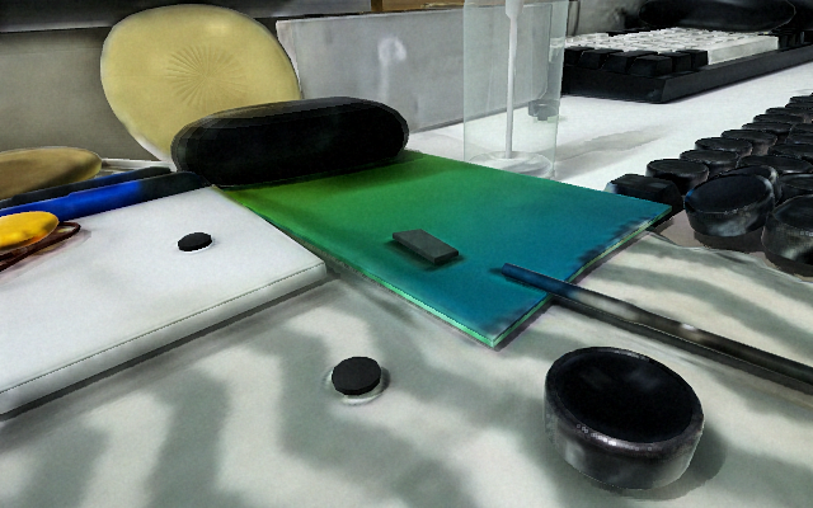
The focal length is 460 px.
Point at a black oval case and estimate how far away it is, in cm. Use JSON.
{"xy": [261, 147], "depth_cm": 14.6}
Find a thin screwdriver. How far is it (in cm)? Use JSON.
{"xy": [619, 310], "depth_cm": 7.6}
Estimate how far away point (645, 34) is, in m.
0.392
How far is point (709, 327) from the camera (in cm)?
7.8
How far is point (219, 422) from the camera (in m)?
0.066
